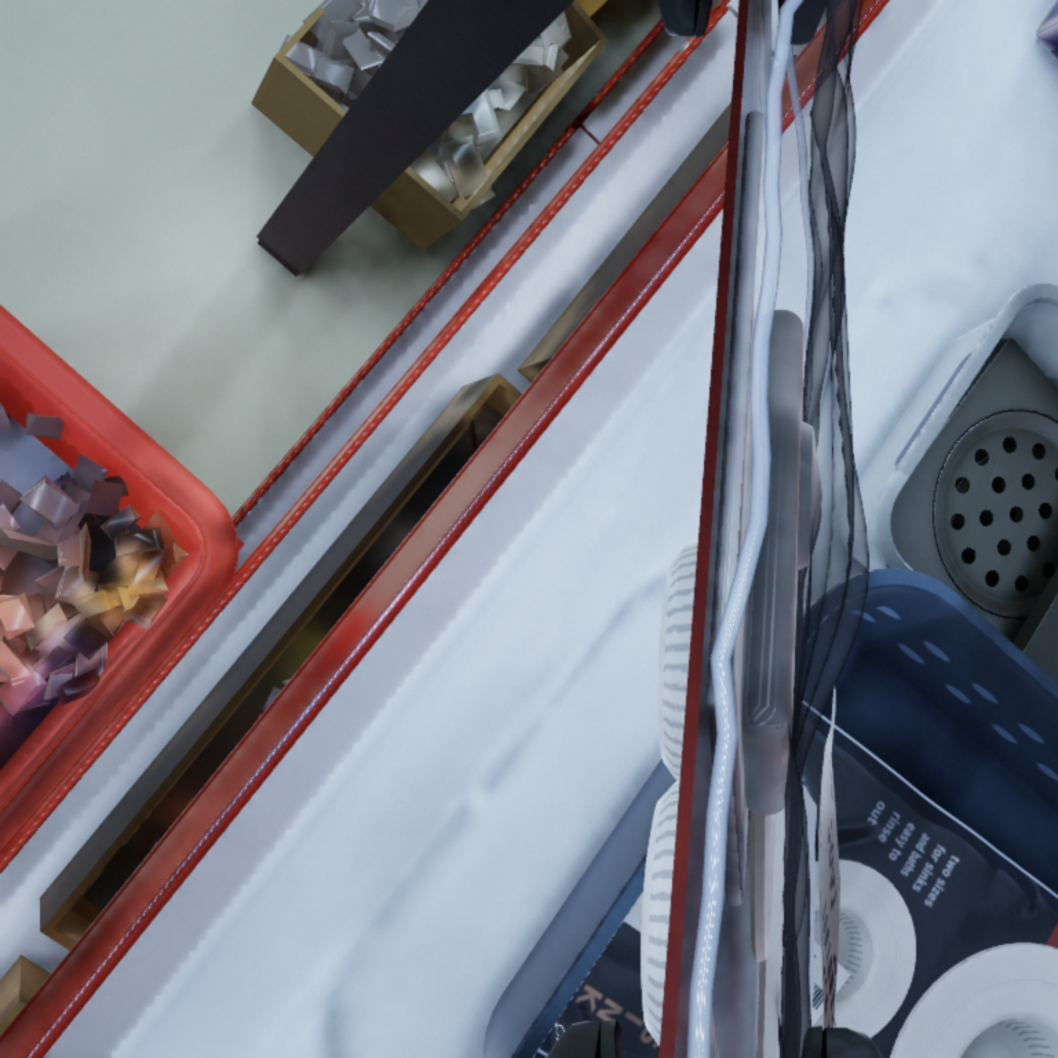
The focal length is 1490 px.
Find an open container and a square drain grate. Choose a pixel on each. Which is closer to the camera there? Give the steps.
Open container: at (241, 675), depth ~ 74.3 cm
Square drain grate: at (1055, 617), depth ~ 56.5 cm
Depths: 56.5 < 74.3
Closer: square drain grate
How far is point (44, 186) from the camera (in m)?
1.073
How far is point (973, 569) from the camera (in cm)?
56.7
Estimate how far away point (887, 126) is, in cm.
57.1
